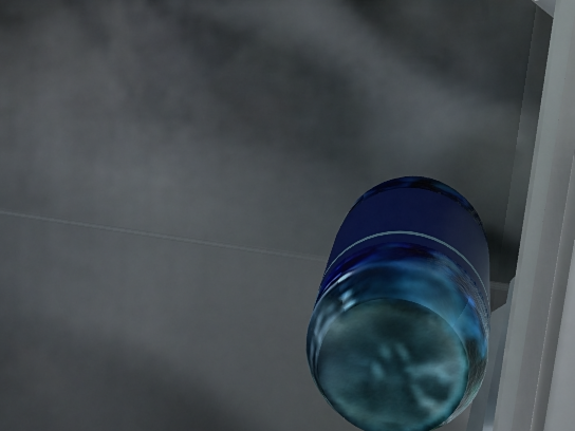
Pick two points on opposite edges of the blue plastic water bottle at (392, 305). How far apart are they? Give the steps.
Real size ≈ 7.0 cm
Opposite edges: (315, 300), (490, 312)
Size in the image = √((490 − 315)² + (312 − 300)²) = 175 px
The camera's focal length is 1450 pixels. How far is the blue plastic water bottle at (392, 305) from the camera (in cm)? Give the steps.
Depth = focal length × real size ÷ size in the image = 1450 × 7.0 ÷ 175 = 58.0 cm
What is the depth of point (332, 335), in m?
0.543
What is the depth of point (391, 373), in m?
0.543
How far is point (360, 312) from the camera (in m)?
0.538
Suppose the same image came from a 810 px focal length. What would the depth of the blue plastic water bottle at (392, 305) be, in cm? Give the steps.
Depth = focal length × real size ÷ size in the image = 810 × 7.0 ÷ 175 = 32.4 cm
